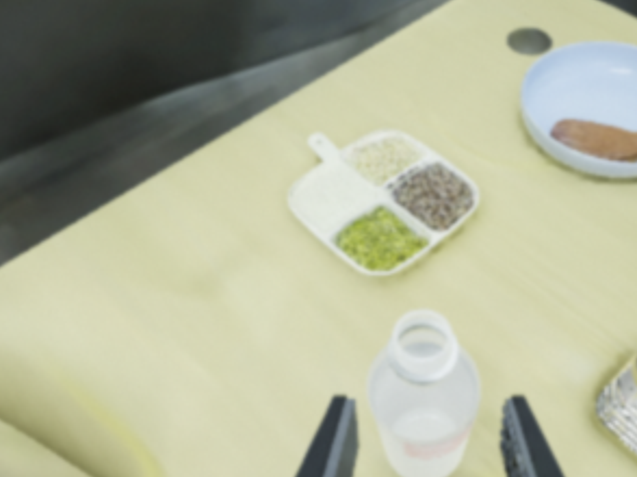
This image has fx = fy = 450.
Q1. What depth does the camera see the point at (113, 382) at? Don't use digits.
A1. forty-three centimetres

Q2. Report the depth value at the blue plate near (586, 81). Don't use digits.
A2. fifty-seven centimetres

Q3. Please tell me the depth of the white divided dish near (434, 237) as seen from the camera. Don't use digits.
A3. forty-four centimetres

Q4. Compare the depth of the bottle near (432, 374) and the point at (35, 293). Which is farther?
A4. the point at (35, 293)

Q5. Depth of the point at (497, 278) from the viewer? Don't use digits.
A5. forty-two centimetres

Q6. Which has the larger depth value, the point at (308, 217) or the point at (209, 417)?
A6. the point at (308, 217)

Q7. How much distance separates the camera from the point at (549, 228)? Don't use digits.
A7. forty-four centimetres

